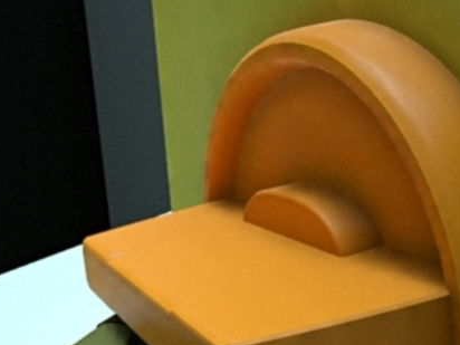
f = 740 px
<question>How far forward must the end effector still travel before its fingertips draw level with point (325, 8)?</question>
<answer>Roughly 0.6 cm.</answer>
<question>I'm aiming for point (325, 8): left or right from here?</question>
<answer>Looks like right.</answer>
<question>Would a 6 cm advance of the TCP along its approach vector fall short of point (173, 117)?</question>
<answer>yep</answer>
<question>Point (173, 117), left of the hand or right of it?</question>
<answer>I'd say right.</answer>
